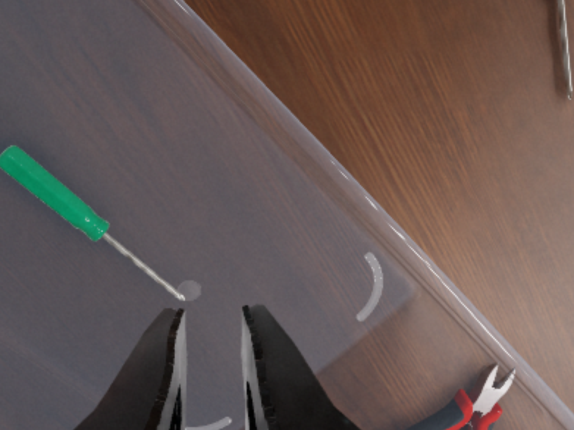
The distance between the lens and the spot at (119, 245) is 20.8cm.
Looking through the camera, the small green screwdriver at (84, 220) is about 19.6cm away.
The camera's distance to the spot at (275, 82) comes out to 19.7cm.
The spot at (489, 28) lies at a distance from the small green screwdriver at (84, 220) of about 18.2cm.
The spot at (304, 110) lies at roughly 20.5cm from the camera.
